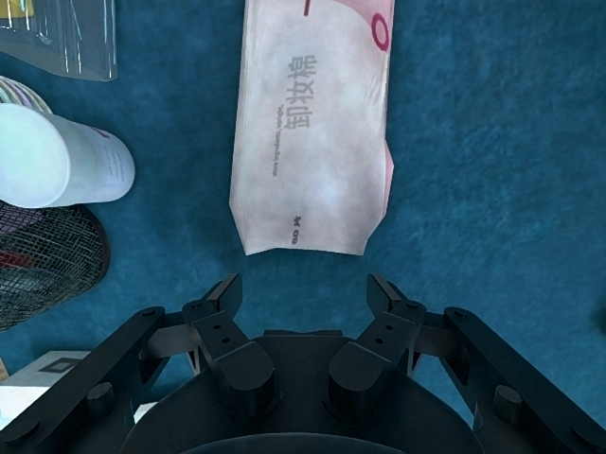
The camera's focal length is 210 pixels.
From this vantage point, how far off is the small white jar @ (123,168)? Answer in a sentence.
I'd say 5.7 inches.
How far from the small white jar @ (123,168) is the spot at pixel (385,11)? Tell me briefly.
Somewhere around 7.5 inches.
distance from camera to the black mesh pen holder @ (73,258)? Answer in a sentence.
The camera is 5.5 inches from the black mesh pen holder @ (73,258).
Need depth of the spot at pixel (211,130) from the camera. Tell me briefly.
About 6.0 inches.
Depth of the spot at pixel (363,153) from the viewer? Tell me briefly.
4.9 inches, roughly.
